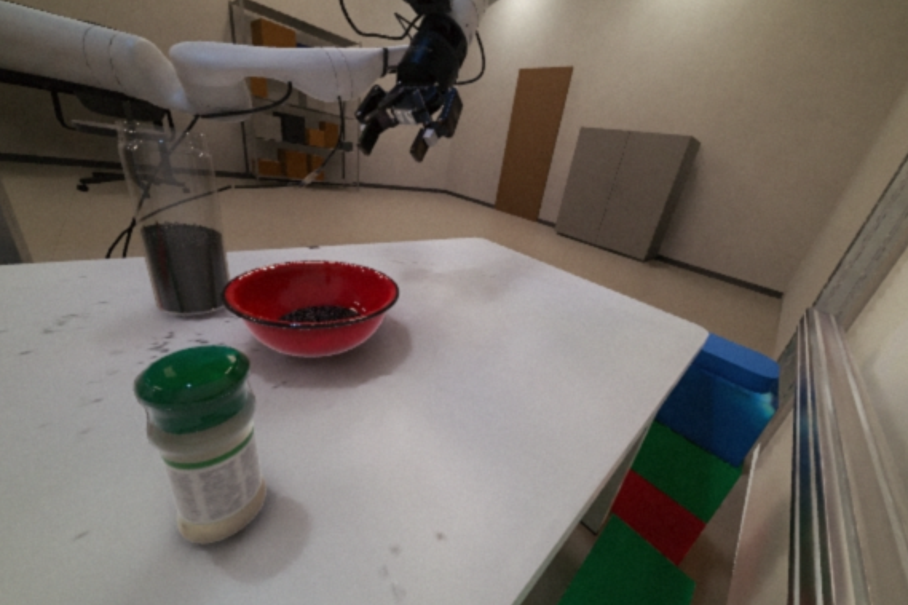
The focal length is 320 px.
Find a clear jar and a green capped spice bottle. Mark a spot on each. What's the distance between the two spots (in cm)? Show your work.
Clear jar: at (192, 227), depth ≈ 31.2 cm
Green capped spice bottle: at (203, 506), depth ≈ 15.5 cm
Gap in the image plane ≈ 22.6 cm
Depth gap = 31.2 - 15.5 = 15.7 cm
Distance = sqrt(gap in the image plane^2 + depth gap^2) = sqrt(22.6^2 + 15.7^2) = 27.5 cm
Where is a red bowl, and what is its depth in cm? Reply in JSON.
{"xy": [315, 281], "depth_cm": 38.3}
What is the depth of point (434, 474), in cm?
22.3
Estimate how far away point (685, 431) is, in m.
0.653
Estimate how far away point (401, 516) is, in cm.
19.4
